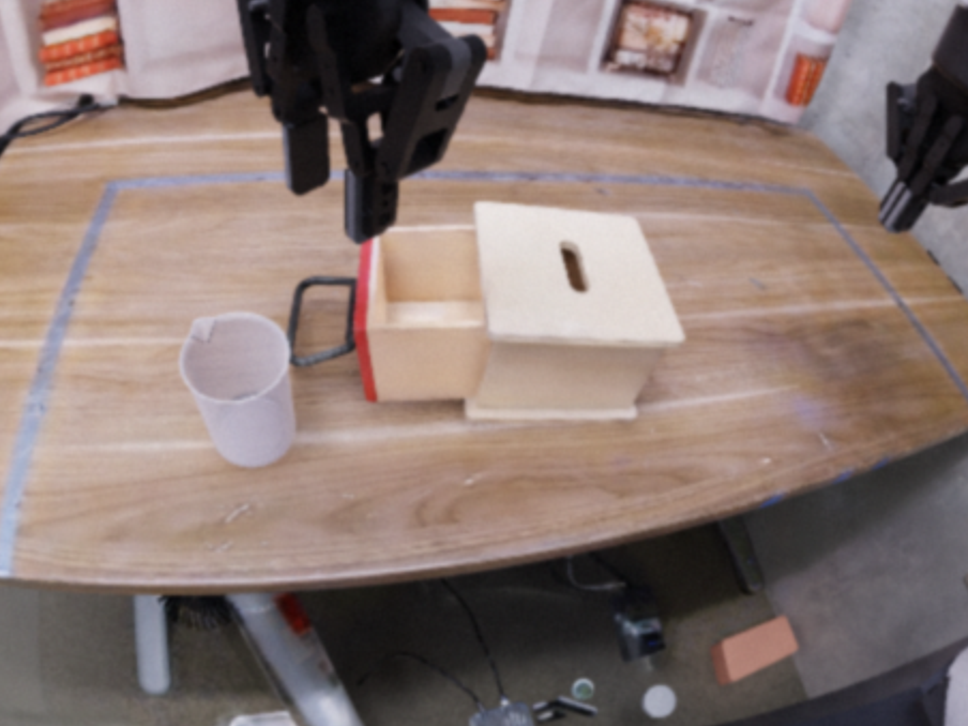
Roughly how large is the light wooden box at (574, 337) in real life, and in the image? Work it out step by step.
Actual span ≈ 18.1 cm
Endpoints: (570, 423), (582, 212)
Span in the image = √((582 − 570)² + (423 − 212)²) = 211 px
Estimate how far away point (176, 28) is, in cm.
62.6
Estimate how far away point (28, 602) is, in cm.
84.2
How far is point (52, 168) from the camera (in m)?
0.569
